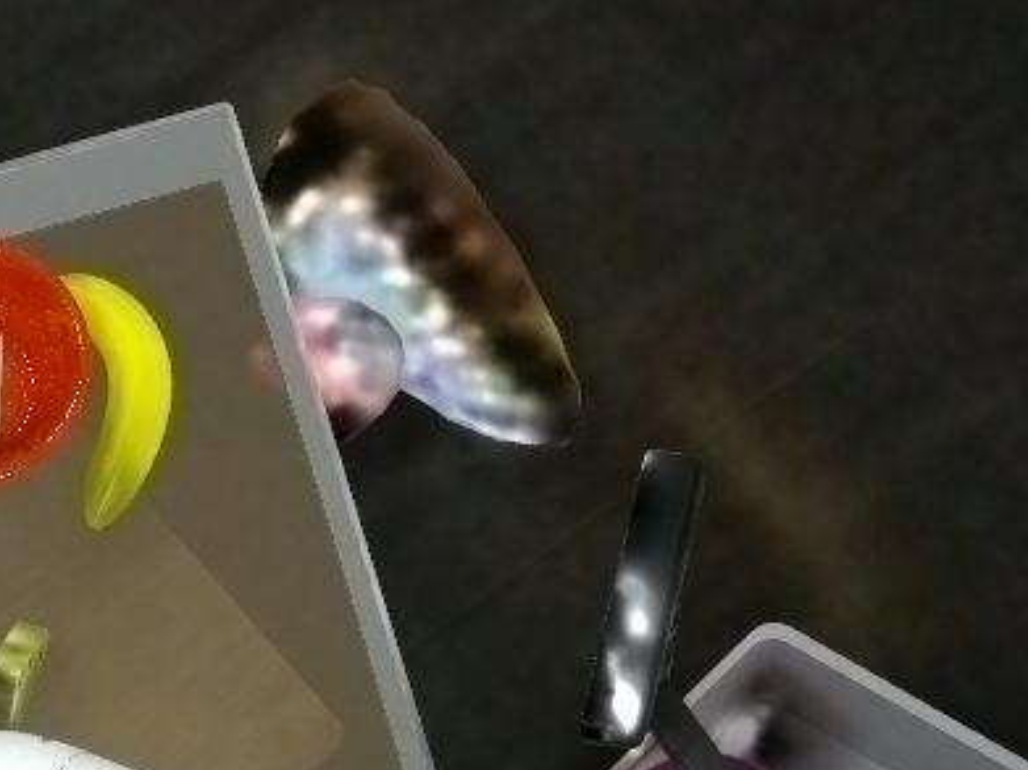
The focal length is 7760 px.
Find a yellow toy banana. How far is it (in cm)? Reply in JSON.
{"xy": [109, 463], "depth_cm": 457.6}
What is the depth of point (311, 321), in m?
5.693
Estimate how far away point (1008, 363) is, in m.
5.715
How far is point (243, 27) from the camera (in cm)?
584.0
